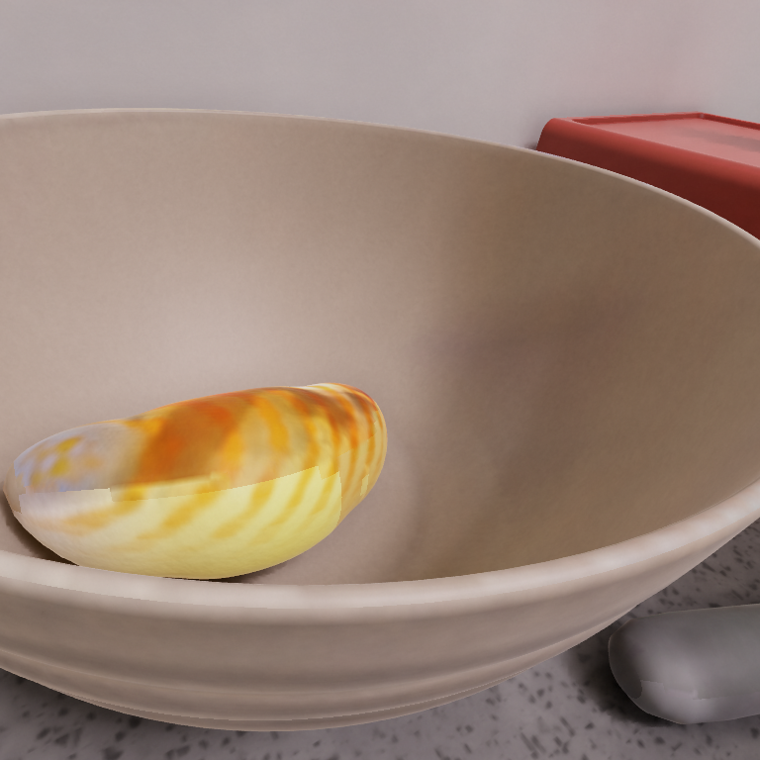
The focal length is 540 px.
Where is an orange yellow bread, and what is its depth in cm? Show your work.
Pixel: (227, 454)
Edge pixels: (22, 525), (385, 452)
Span in the image = √((385 − 22)² + (525 − 452)²) = 370 px
Physical span ≈ 8.6 cm
Distance from the camera = focal length × physical span ÷ span in the image = 540 × 8.6 ÷ 370 = 12.6 cm
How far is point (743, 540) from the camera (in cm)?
17.0
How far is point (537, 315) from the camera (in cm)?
16.8
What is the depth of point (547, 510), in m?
0.131
